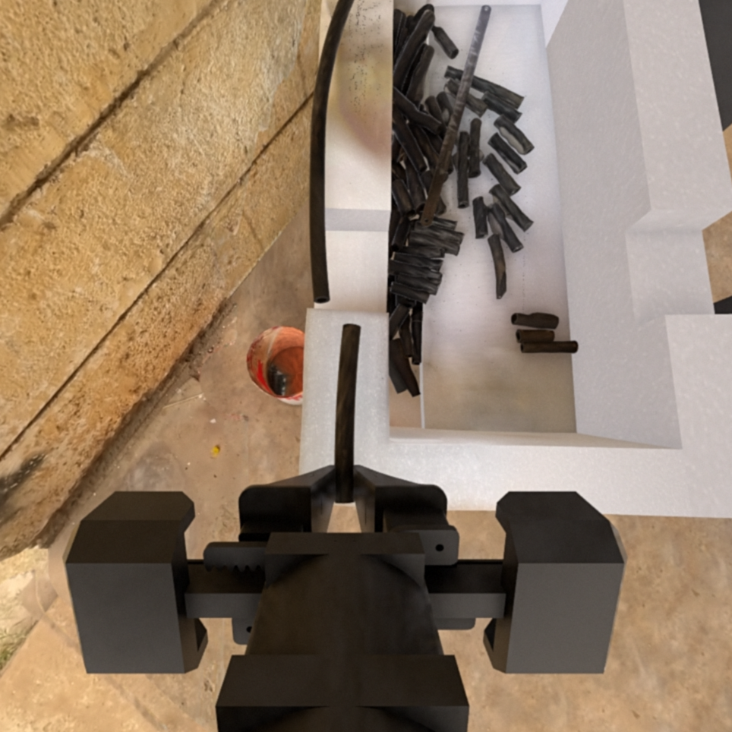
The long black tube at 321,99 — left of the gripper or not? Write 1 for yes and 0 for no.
1
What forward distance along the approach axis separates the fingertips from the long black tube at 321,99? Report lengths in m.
Looks like 0.109 m.
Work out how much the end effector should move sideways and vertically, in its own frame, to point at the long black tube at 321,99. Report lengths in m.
It's 0.019 m left and 0.243 m up in the gripper's frame.
